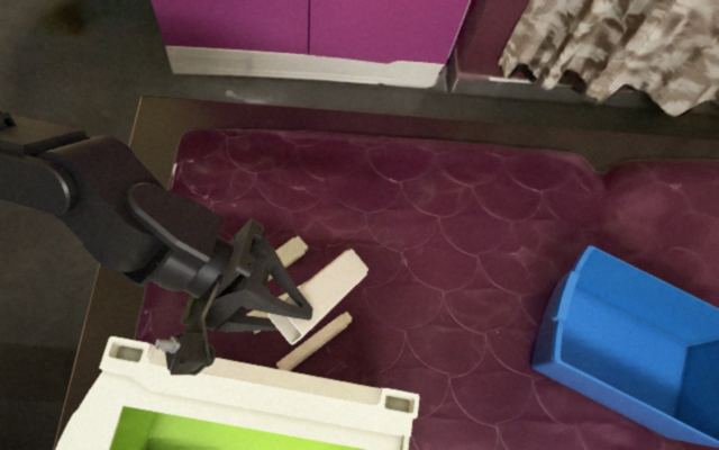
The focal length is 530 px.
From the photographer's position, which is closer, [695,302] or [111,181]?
[111,181]

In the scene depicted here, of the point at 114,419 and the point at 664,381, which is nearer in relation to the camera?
the point at 114,419

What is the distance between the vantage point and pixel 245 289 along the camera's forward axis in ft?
1.465

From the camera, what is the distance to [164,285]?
1.454 ft

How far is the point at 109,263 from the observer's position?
0.438 meters

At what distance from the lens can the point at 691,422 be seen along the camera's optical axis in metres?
0.968

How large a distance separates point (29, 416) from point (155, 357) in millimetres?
799

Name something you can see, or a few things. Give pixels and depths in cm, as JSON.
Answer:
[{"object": "white plastic leg", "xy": [344, 321], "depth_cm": 98.7}, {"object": "blue bin", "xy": [669, 334], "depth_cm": 106.9}]

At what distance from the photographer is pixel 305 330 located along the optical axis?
497 millimetres

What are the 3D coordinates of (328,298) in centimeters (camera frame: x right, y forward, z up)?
(-3.2, 54.7, -7.7)

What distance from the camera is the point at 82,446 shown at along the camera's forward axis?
534 mm

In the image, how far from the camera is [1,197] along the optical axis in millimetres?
434

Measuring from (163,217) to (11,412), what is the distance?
1.010 meters

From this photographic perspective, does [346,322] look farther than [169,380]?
Yes

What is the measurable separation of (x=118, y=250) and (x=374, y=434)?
1.095 ft

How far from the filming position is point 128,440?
656 millimetres

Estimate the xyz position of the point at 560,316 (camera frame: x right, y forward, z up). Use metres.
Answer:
(0.340, 0.892, -0.155)

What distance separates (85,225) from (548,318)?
2.722ft
